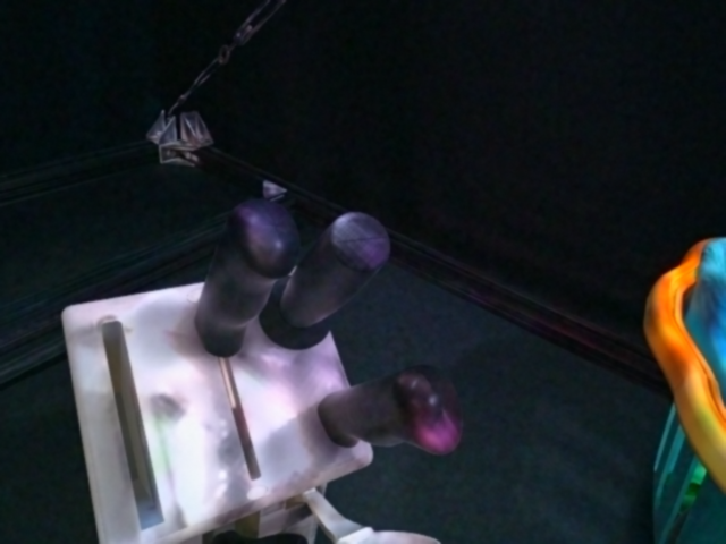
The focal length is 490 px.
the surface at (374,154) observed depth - 419 mm.
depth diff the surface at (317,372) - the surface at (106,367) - 21 mm.
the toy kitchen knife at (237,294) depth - 110 mm.
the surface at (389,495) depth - 247 mm.
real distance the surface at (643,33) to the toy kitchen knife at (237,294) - 294 mm.
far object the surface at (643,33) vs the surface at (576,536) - The surface at (643,33).
